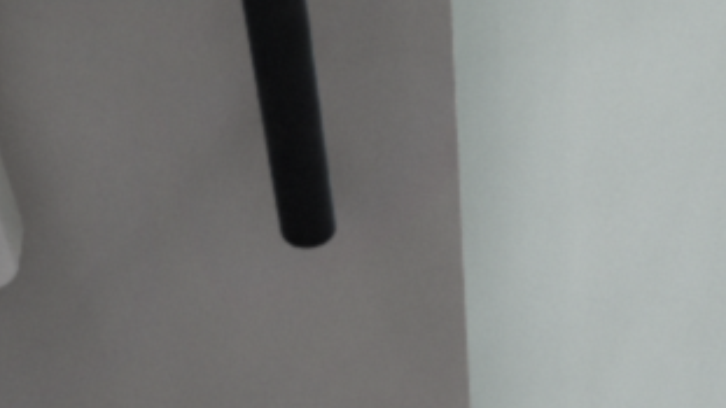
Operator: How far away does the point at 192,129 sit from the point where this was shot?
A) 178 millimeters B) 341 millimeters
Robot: B)
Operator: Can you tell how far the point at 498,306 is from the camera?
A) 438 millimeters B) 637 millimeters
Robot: A)
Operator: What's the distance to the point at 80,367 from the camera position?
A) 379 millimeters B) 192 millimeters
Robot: A)
